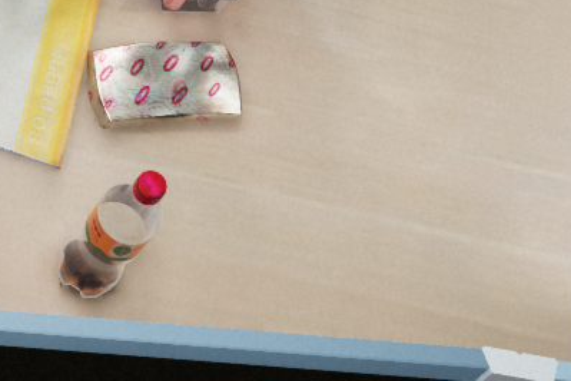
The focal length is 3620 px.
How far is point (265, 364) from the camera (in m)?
2.395
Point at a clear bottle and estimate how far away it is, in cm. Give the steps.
Location: (95, 265)
Endpoints: (86, 218), (135, 257)
Apparent size = sqrt((135 - 86)^2 + (257 - 218)^2) = 63 px
Real size: about 6.0 cm
Depth = focal length * real size / apparent size = 3620 * 6.0 / 63 = 344.8 cm
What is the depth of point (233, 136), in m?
3.708
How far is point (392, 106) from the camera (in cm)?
377.0
